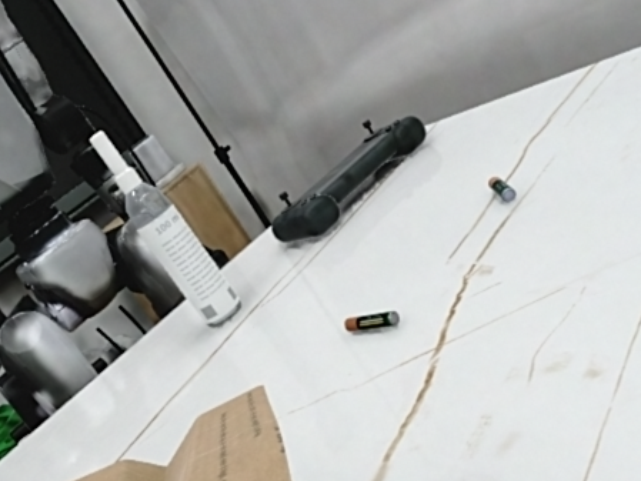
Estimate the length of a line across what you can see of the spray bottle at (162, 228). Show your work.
Actual size ≈ 21.8 cm
Opposite edges: (95, 135), (229, 319)
Apparent size = √((229 - 95)² + (319 - 135)²) = 228 px
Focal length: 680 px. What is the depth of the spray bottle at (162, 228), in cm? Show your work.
Depth = focal length · actual size / apparent size = 680 · 21.8 / 228 = 65.0 cm
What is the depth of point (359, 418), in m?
0.39
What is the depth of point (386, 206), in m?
0.69
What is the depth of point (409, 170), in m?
0.75
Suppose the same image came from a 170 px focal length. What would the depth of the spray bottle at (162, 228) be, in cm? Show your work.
Depth = focal length · actual size / apparent size = 170 · 21.8 / 228 = 16.3 cm
